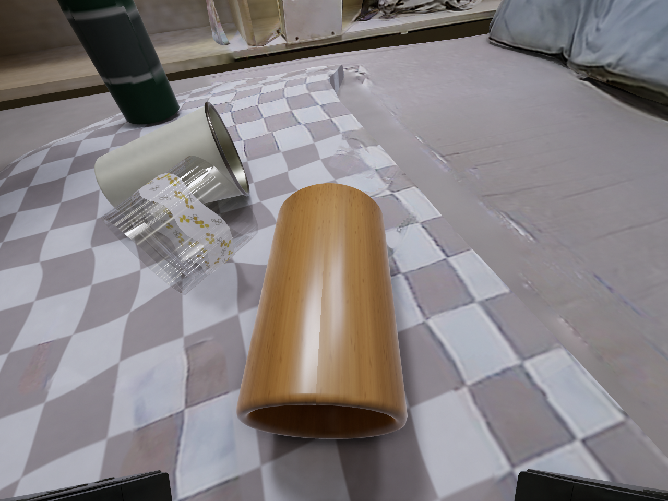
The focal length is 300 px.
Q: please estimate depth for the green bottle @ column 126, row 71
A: About 35.0 cm.
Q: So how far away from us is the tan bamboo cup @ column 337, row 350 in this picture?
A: About 11.0 cm.
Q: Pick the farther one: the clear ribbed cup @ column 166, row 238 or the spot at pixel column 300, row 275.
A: The clear ribbed cup @ column 166, row 238.
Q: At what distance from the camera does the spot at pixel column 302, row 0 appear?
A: About 60.5 cm.
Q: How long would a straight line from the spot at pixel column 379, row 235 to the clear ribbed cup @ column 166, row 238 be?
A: About 12.2 cm.
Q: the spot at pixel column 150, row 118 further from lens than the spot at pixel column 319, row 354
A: Yes.
